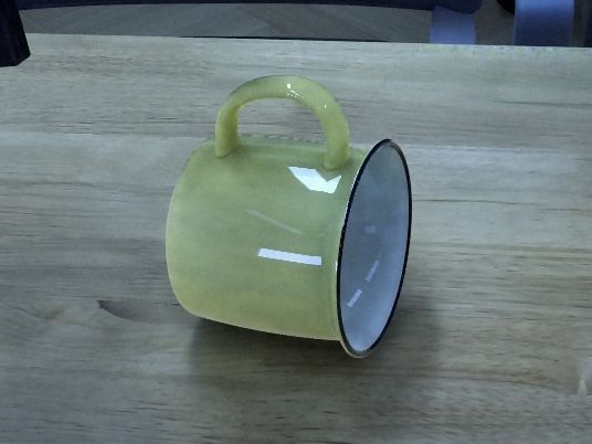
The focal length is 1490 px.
Please tell me the depth of the yellow cup located at (331, 249) as seen from the camera.
Answer:
613 millimetres
The surface at (41, 178) and the surface at (490, 383): which one is nearer to the camera?
Answer:
the surface at (490, 383)
Along the viewing direction, how far away is the surface at (553, 296)?
Answer:
702 millimetres
please estimate depth for the surface at (497, 22)
Answer:
2449 millimetres
What distance is the surface at (120, 401) from the camera at?
Answer:
647 millimetres
The surface at (330, 299) is how far from the camera?
Answer:
618 millimetres
The surface at (484, 368): less than 270 millimetres from camera?
Answer:
no
Straight-line distance, the surface at (490, 383) to the yellow cup located at (331, 249)?
Answer:
100 millimetres
